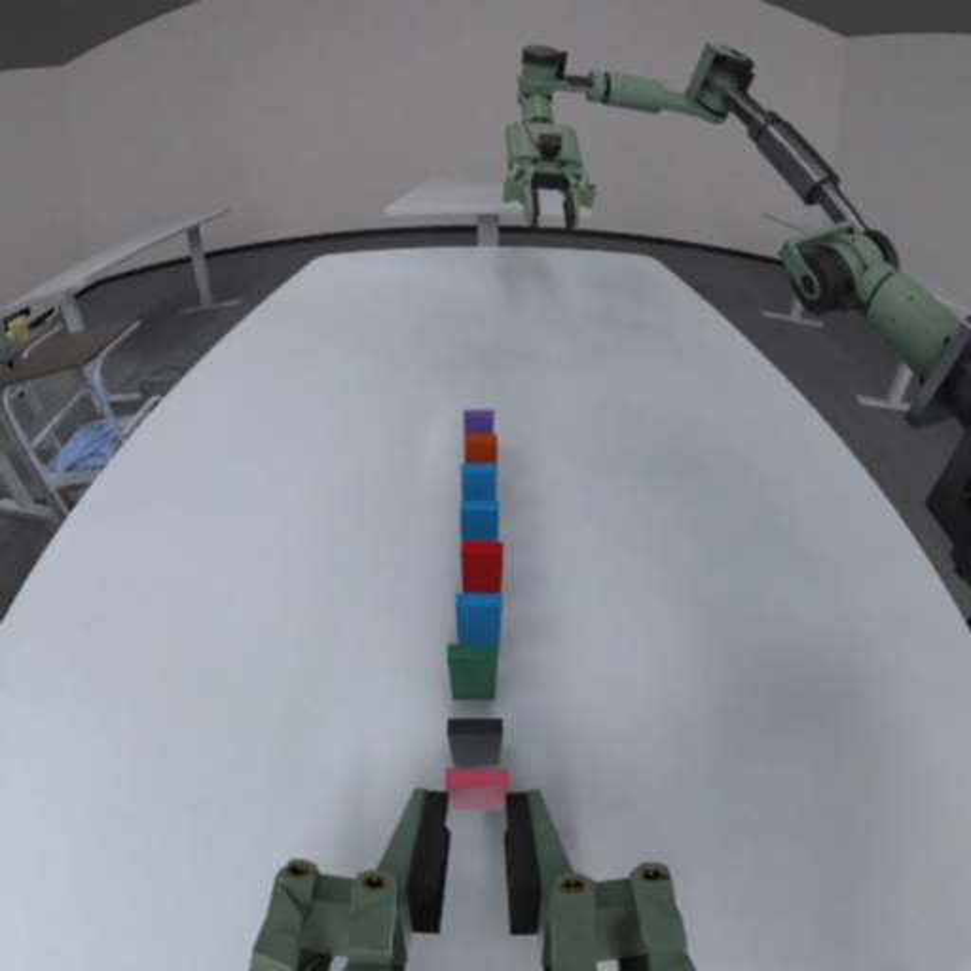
What two moves in the plane normal to the approach direction would put the TCP in line with the black domino at [482, 742], in cm?
Answer:
right by 0.2; up by 1.9
Looking down the gripper's axis, how far ahead of the tips is the black domino at [482, 742], in cm? Number only.
Answer:
2.6
tcp to the red domino at [473, 556] along the approach axis, how far
I need it in cm. Number only.
Answer:
8.7
Is the arm lined up on the green domino at [478, 681], give or take 1cm? (yes/no)
Answer:
No
How far does the TCP still need to travel forward to reach the level of the green domino at [478, 681], in cm? Number only.
Answer:
5.9
By how much, and which way, is the red domino at [473, 556] off to the side of the gripper, in cm?
Answer:
left by 0.3
